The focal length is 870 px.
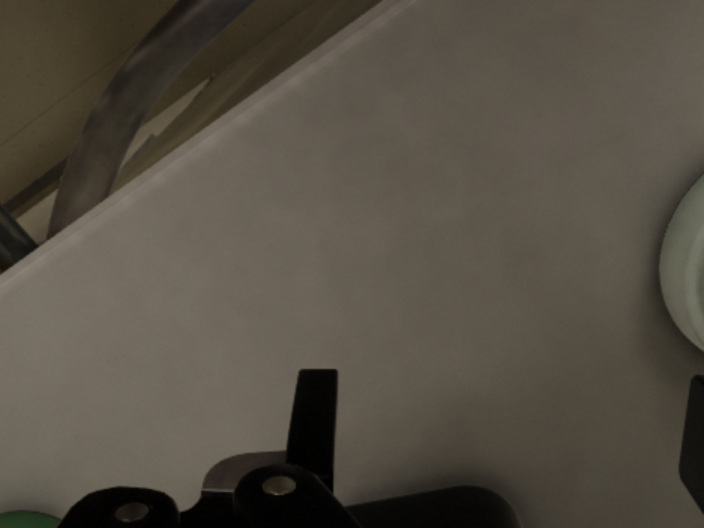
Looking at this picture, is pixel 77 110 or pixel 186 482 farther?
pixel 77 110

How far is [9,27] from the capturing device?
3.812 feet

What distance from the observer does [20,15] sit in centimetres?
115.6

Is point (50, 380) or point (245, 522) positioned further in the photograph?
point (50, 380)

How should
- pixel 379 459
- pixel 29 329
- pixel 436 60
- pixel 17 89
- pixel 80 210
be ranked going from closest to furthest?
pixel 436 60, pixel 29 329, pixel 379 459, pixel 80 210, pixel 17 89

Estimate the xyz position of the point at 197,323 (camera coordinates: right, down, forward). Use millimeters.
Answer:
(-66, 25, 368)

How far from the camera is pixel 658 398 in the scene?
38.2 cm

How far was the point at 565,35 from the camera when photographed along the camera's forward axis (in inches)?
12.74

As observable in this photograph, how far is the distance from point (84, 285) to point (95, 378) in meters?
0.044

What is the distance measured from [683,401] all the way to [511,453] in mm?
79

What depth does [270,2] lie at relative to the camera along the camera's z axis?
1150 millimetres

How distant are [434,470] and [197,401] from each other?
0.367 feet

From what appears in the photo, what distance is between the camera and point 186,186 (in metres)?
0.346

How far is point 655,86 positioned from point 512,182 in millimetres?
64

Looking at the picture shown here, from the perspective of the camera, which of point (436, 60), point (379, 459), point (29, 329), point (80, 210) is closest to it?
point (436, 60)

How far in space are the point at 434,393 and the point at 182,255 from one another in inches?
4.90

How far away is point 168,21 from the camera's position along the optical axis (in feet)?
1.305

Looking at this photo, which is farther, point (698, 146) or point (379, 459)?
point (379, 459)

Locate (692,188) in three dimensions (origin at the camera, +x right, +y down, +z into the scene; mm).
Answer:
(134, -30, 341)

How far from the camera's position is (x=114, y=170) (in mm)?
433

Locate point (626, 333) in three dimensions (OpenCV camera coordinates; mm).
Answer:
(117, 30, 370)

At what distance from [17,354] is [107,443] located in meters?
0.057

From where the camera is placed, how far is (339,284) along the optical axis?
362 mm
